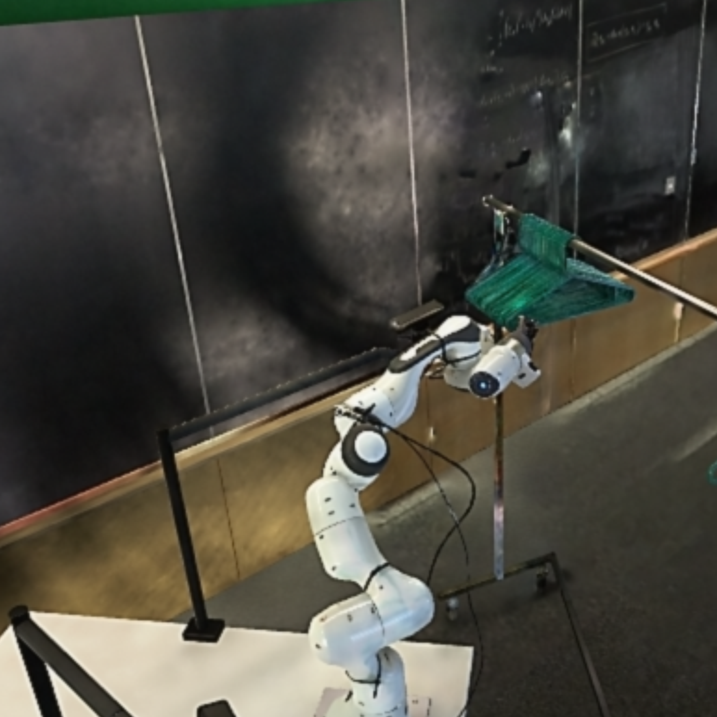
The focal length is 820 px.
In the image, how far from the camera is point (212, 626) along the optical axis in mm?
2143

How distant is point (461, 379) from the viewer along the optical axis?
6.373ft

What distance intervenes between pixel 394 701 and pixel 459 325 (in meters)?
0.821

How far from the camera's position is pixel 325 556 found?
1.663 meters

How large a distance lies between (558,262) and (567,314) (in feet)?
0.494

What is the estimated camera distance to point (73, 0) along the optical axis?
2412 millimetres

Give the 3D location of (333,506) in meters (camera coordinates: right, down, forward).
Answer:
(-0.044, 0.295, 1.676)

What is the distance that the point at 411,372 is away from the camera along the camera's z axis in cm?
185.6

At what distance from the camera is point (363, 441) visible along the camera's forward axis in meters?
1.698

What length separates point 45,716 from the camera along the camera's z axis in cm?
152.5

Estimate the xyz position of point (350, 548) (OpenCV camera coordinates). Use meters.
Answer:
(-0.010, 0.374, 1.644)

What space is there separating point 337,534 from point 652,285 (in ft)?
2.914

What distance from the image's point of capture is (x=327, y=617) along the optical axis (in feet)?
5.241

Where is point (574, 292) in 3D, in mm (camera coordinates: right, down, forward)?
(635, -194, 2329)

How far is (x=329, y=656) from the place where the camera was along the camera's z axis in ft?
5.167
